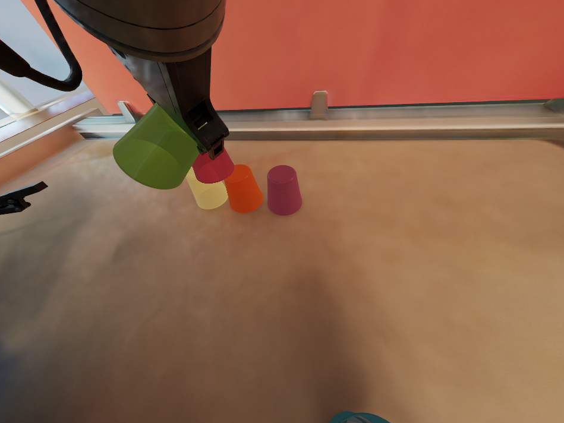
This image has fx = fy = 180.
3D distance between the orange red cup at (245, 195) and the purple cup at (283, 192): 8.0 cm
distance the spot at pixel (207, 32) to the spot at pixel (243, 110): 72.7 cm
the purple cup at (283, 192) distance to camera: 32.3 cm
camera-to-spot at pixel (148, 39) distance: 5.2 cm
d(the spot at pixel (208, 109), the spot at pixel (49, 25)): 7.2 cm
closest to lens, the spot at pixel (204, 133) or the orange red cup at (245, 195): the spot at pixel (204, 133)
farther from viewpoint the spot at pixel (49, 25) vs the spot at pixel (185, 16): the spot at pixel (49, 25)
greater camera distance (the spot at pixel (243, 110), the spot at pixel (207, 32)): the spot at pixel (243, 110)
